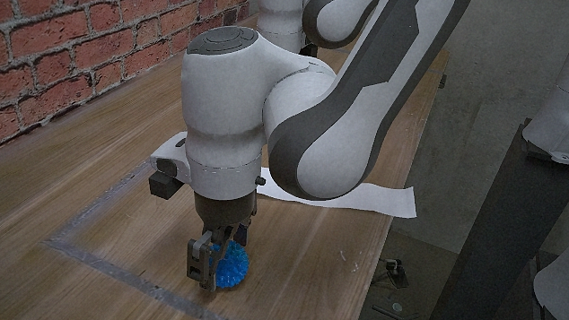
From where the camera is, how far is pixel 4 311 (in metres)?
0.55

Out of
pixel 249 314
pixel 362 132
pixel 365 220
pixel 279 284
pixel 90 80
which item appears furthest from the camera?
pixel 90 80

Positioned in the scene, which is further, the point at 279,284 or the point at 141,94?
the point at 141,94

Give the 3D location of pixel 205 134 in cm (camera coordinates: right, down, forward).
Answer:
(-8.0, -2.6, 42.7)

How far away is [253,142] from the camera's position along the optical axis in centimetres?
45.7

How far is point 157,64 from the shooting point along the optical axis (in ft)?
3.92

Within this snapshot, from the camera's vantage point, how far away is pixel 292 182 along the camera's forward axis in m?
0.38

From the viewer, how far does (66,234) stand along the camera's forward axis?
0.67 m

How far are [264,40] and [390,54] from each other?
0.14 m

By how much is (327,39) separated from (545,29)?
3.270 ft

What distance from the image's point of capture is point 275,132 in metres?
0.38

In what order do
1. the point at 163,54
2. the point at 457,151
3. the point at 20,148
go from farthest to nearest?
the point at 457,151
the point at 163,54
the point at 20,148

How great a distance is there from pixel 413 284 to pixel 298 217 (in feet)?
3.86

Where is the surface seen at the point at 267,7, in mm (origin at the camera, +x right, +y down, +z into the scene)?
(-30, -273, 754)

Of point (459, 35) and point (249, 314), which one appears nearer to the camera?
point (249, 314)

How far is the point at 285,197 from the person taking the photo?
30.29 inches

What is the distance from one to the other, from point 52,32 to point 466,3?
0.83m

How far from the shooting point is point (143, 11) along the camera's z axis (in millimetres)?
1079

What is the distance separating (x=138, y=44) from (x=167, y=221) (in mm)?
593

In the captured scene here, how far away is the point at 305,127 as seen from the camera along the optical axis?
0.35m

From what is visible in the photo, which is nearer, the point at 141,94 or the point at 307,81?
the point at 307,81

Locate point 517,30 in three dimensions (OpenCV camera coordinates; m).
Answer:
(0.751, -0.417, 1.355)

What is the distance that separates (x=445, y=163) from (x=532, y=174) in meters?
0.69
